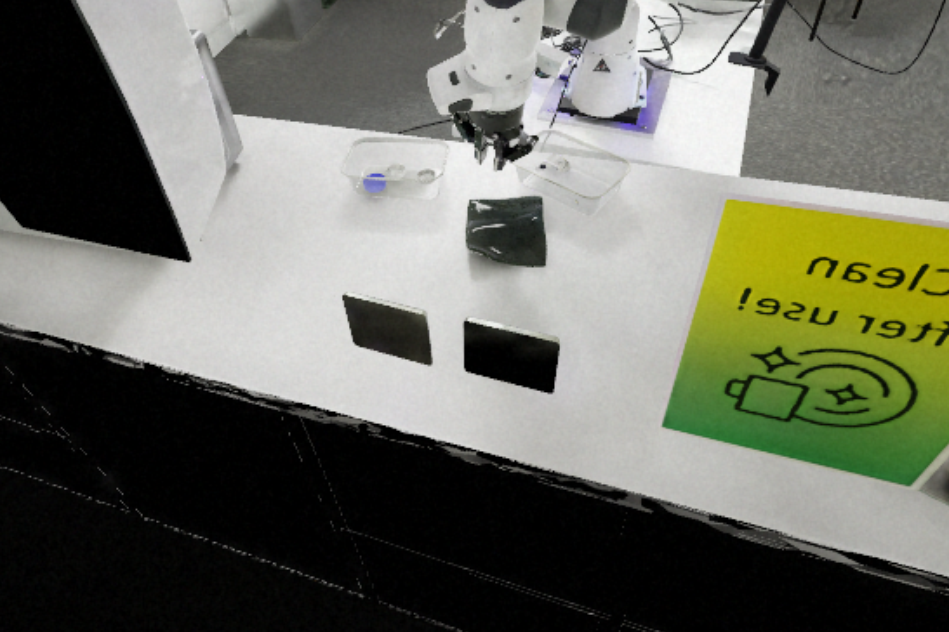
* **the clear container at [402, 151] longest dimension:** 17.8 cm.
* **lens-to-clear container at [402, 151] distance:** 116.6 cm.
